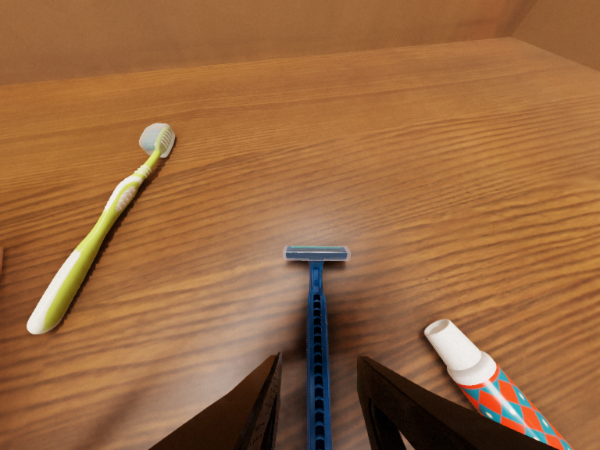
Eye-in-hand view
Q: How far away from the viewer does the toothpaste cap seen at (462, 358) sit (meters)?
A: about 0.086 metres
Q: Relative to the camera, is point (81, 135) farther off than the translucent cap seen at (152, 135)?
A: yep
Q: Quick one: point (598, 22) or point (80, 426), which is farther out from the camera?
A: point (598, 22)
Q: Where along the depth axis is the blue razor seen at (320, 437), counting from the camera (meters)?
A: about 0.079 metres
